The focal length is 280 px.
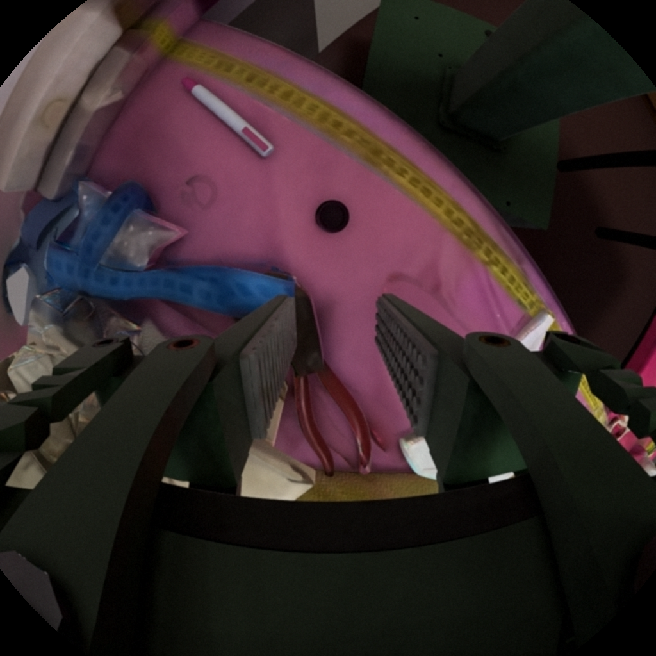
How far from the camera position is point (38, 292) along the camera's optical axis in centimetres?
16.3

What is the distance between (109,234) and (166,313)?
0.072 meters

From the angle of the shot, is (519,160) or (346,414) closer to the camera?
(346,414)

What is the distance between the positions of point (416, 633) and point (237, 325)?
0.072 m

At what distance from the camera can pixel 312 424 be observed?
0.211m

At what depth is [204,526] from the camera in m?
0.017

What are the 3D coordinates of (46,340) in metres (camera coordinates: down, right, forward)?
(0.008, -0.177, 0.113)

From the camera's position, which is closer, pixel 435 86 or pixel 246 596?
pixel 246 596

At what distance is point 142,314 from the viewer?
161 mm

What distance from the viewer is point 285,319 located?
0.307ft

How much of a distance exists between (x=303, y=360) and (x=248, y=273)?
0.068 metres

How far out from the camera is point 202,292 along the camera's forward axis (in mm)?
173

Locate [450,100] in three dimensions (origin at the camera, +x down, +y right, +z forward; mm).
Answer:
(-505, 271, 437)

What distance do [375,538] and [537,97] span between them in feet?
1.788

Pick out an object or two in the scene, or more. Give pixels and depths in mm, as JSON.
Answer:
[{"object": "black button", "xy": [327, 217], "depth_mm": 162}, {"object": "red handled pliers", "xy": [307, 355], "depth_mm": 187}]

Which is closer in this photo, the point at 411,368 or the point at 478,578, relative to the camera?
the point at 478,578

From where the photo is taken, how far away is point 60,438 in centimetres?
9.5

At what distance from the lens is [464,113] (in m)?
0.402
